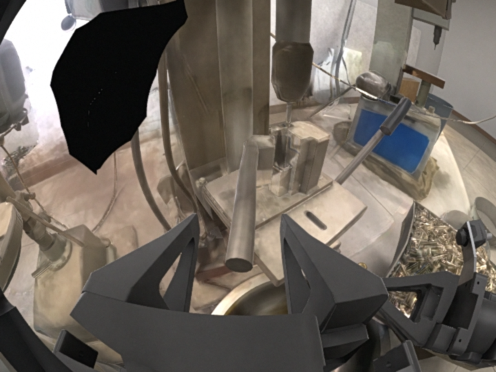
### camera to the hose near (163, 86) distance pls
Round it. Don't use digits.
twenty-one centimetres

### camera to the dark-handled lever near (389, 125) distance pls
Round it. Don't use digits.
twenty-eight centimetres

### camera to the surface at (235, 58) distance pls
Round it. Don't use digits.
twenty-three centimetres

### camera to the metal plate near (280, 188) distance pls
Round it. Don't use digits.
twenty-five centimetres

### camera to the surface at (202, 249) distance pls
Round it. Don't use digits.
forty-six centimetres

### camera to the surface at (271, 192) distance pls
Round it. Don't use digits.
twenty-seven centimetres

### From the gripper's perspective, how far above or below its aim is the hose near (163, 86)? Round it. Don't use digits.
up seven centimetres

